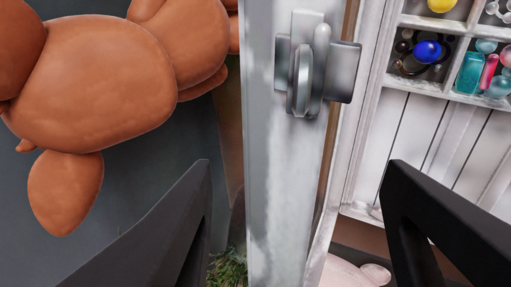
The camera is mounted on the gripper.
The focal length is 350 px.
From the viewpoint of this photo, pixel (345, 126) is 306 mm away.
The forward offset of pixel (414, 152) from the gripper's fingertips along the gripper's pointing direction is 174 mm.
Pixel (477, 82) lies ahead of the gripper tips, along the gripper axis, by 152 mm.
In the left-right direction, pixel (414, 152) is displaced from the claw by 135 mm to the right.
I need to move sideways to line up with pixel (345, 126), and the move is 67 mm to the right.
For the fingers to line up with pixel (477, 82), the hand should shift 147 mm to the right.
